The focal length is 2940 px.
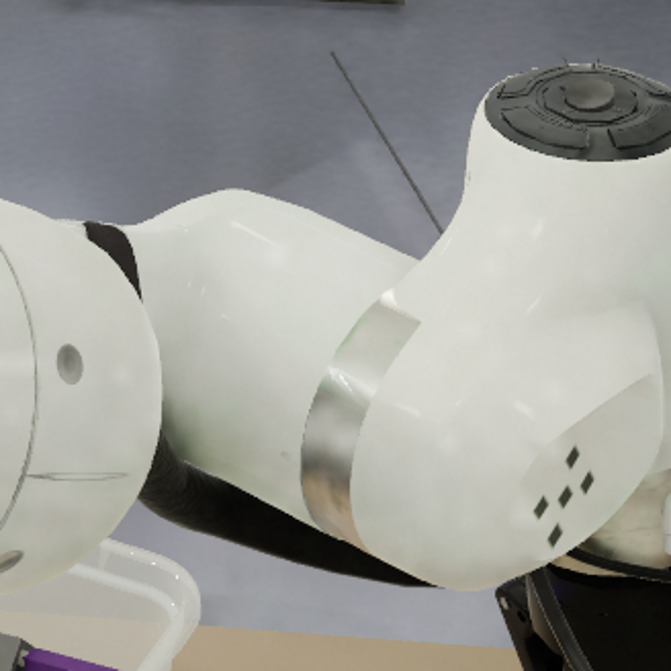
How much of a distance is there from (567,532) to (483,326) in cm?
7.6

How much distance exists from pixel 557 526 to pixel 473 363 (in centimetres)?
6.4

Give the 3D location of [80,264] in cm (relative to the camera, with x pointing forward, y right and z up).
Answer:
(75.7, -6.5, 1.8)

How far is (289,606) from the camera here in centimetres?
297.5

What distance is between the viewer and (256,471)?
0.961 m

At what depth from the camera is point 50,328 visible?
0.730 metres

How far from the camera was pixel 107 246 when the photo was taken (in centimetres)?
92.1

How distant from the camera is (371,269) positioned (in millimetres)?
956

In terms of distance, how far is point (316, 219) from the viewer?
3.244ft

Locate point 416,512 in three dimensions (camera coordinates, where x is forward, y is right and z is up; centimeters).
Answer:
(91.5, 2.5, -5.5)

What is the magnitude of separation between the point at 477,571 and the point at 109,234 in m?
0.158

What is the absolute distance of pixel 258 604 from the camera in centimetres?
297.7

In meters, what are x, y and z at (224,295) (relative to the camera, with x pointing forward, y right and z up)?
(0.960, -0.036, 0.013)

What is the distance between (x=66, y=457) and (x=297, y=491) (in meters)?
0.225

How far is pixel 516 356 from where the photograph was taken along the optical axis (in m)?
0.918

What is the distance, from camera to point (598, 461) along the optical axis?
0.938m
